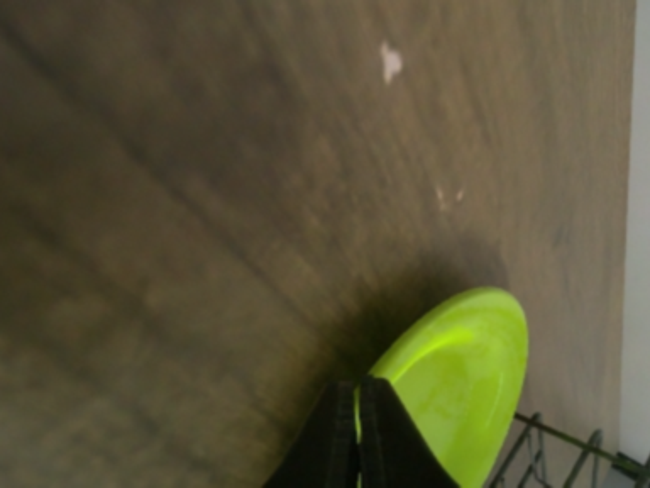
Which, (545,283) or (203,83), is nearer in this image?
(203,83)

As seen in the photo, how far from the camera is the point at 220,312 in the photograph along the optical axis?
11.2cm

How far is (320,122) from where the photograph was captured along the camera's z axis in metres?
0.114

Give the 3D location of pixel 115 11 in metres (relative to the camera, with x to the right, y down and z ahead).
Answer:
(-0.035, -0.039, 0.079)

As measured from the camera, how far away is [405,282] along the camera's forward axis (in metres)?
0.160

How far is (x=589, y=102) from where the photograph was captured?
0.221 m

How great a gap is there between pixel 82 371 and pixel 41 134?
0.047 meters

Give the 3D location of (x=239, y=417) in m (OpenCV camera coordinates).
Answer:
(-0.023, 0.048, 0.127)

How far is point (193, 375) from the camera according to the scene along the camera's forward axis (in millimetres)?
113

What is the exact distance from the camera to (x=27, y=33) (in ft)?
0.240

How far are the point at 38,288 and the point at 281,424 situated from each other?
3.22 inches

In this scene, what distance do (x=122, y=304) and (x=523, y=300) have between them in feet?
0.700

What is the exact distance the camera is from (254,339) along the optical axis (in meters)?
0.122

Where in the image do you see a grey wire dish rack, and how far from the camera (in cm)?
(649, 465), 21.3 cm

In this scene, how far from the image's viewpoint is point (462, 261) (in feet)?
0.602

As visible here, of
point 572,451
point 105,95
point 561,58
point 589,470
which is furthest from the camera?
point 589,470

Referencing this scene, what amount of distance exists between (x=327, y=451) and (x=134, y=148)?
0.210 feet

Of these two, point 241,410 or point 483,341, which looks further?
point 483,341
